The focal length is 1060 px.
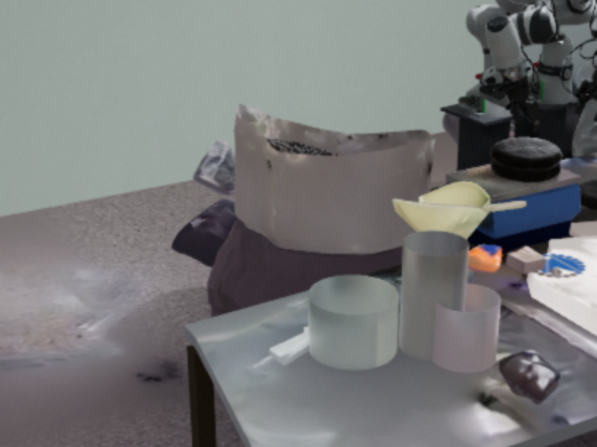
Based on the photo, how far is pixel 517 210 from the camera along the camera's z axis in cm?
314.5

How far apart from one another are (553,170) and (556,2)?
0.94 meters

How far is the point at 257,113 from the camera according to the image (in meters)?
3.28

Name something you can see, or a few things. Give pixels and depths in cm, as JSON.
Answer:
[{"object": "short grey-green cylinder", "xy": [354, 343], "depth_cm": 253.1}, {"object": "black round cake", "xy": [539, 159], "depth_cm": 317.1}, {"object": "pale yellow dustpan", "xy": [465, 198], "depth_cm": 293.6}]

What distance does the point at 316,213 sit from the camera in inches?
120.84

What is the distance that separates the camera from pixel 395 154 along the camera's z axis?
3061mm

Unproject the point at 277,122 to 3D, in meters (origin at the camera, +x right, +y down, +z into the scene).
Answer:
(-0.065, -0.320, 3.373)

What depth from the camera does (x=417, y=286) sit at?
2.54 m

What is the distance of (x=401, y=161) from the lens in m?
3.10

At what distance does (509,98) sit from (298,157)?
67.4 centimetres

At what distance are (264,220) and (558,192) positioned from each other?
0.88 m

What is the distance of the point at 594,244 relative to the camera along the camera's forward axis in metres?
3.09

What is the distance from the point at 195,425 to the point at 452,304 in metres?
0.77

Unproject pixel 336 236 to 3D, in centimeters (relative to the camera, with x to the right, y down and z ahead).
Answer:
(11.1, 3.9, 312.0)

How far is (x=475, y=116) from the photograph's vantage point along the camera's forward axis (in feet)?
12.71

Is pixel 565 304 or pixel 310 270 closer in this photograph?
pixel 565 304

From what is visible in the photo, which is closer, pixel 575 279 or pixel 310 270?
pixel 575 279
